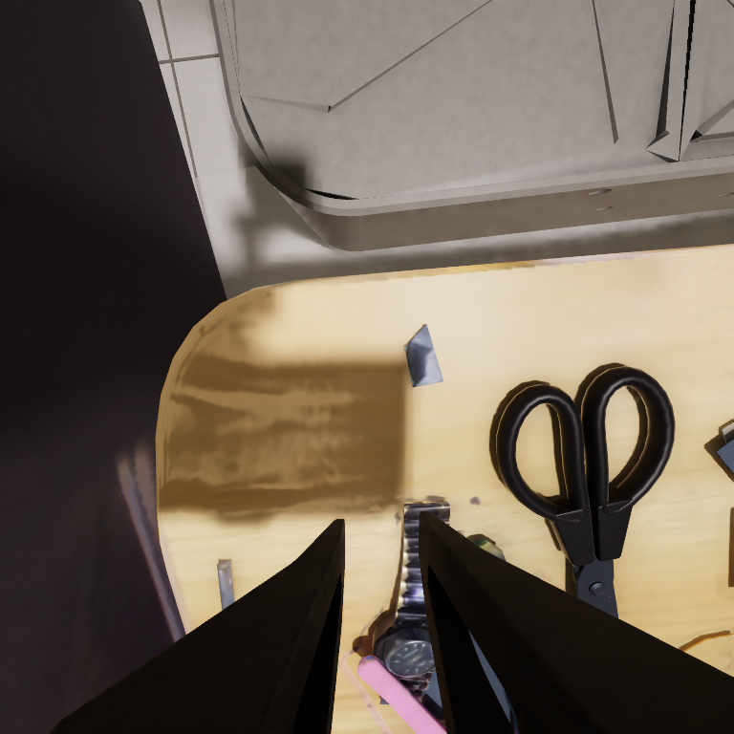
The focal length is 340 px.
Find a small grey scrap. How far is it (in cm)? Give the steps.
Location: (420, 374)
Edges: (417, 332), (428, 385)
Span in the image = √((428 - 417)² + (385 - 332)²) = 54 px
True span ≈ 2.0 cm
Distance = focal length × true span / span in the image = 340 × 2.0 / 54 = 12.6 cm
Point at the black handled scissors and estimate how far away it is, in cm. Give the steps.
Location: (601, 535)
Edges: (496, 450), (642, 497)
Span in the image = √((642 - 496)² + (497 - 450)²) = 153 px
True span ≈ 6.2 cm
Distance = focal length × true span / span in the image = 340 × 6.2 / 153 = 13.8 cm
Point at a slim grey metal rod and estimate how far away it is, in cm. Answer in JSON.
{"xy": [228, 596], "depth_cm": 14.6}
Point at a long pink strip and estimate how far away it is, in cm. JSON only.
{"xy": [378, 677], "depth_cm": 15.0}
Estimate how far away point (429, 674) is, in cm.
15.6
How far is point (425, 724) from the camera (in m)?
0.15
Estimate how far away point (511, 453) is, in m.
0.13
